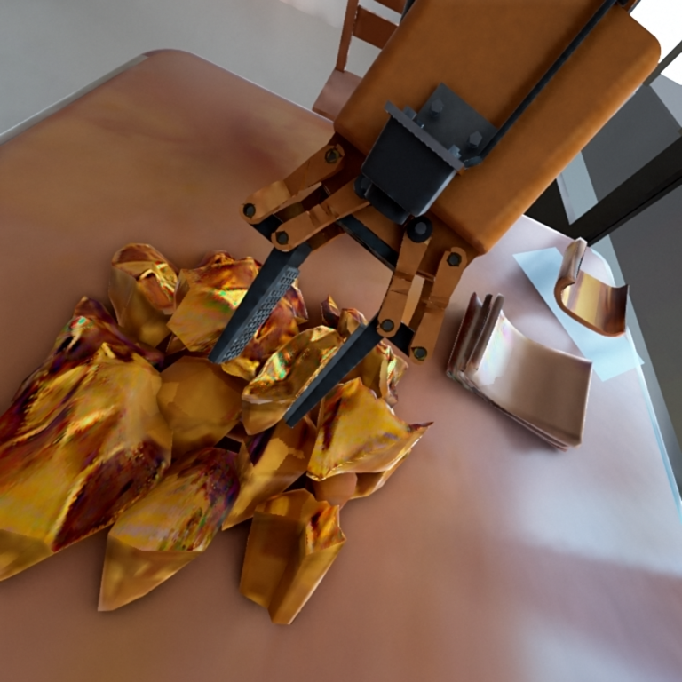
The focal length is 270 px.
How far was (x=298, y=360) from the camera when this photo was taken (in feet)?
0.64

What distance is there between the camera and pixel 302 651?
0.569 ft

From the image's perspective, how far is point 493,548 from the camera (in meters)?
0.23

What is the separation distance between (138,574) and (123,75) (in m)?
0.55

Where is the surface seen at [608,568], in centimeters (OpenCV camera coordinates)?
(24.4, 20.8, 24.8)

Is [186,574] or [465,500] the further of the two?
[465,500]

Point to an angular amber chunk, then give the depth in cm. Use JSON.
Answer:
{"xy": [281, 554], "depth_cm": 16.5}

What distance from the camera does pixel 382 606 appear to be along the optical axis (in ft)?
0.64

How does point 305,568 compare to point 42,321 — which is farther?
point 42,321

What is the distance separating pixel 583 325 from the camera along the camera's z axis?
1.243 feet

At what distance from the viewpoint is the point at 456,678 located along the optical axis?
0.616 ft

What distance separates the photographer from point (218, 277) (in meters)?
0.17

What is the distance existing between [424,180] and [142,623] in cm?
26.9

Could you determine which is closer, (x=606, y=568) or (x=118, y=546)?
(x=118, y=546)

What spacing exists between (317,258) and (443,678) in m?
0.36

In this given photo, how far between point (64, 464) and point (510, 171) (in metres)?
0.26

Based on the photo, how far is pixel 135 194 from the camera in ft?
0.94

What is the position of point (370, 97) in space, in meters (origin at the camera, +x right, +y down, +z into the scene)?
(0.011, -0.093, 0.103)
